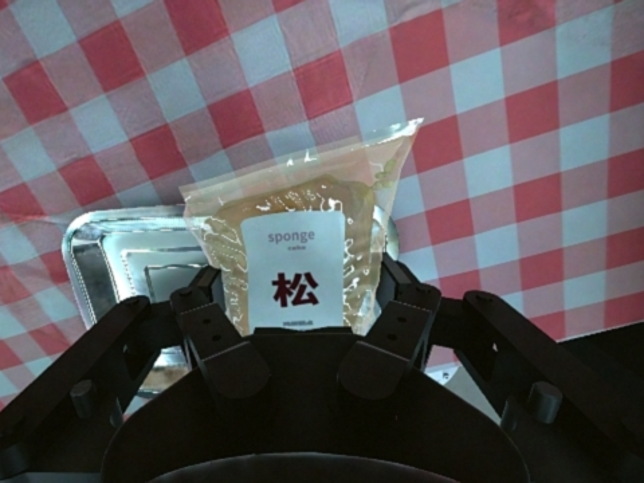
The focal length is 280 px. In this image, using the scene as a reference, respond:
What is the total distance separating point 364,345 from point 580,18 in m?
0.235

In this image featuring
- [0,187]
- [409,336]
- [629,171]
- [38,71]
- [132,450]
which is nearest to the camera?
[132,450]

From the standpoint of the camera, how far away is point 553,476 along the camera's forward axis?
0.060 meters

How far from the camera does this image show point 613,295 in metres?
0.261

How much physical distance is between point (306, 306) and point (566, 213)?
212 millimetres

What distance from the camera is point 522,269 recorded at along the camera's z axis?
0.244 metres

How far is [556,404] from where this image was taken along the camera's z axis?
69 mm

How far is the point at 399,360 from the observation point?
6.6 cm

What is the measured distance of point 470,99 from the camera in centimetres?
19.4

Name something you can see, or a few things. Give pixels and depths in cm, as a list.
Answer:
- wrapped pastry packet [278, 262]: 12.3 cm

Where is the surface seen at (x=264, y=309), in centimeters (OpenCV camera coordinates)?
(-2.9, 3.2, 13.1)

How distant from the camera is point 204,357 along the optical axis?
65mm

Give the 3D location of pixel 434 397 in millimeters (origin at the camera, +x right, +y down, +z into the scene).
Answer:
(24, 35, 67)

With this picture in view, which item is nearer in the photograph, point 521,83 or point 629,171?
point 521,83

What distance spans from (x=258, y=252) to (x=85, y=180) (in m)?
0.167

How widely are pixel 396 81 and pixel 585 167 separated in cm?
14.4

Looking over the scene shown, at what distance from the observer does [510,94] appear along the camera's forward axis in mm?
195

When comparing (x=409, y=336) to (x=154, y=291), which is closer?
(x=409, y=336)
